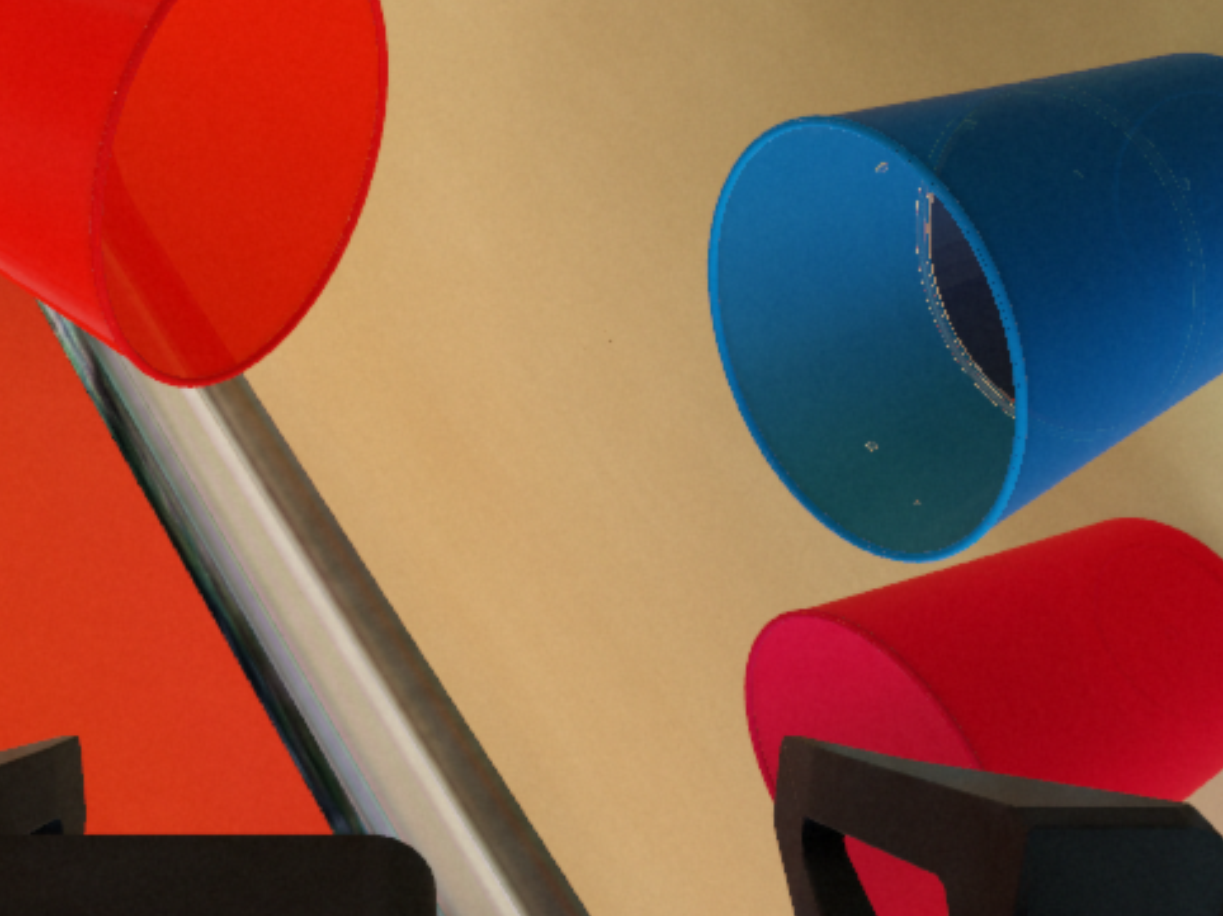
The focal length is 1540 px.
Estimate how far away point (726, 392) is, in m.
0.45
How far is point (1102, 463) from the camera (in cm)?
32.8
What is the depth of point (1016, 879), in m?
0.14
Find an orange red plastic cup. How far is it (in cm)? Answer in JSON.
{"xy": [229, 82], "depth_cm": 28.7}
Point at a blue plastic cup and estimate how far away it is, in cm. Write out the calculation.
Position in the image: (1023, 287)
Edge pixels: (954, 94), (1036, 497)
Apparent span = √((1036 − 954)² + (497 − 94)²) = 411 px
Physical span ≈ 6.5 cm
Distance from the camera = focal length × physical span ÷ apparent span = 1540 × 6.5 ÷ 411 = 24.4 cm
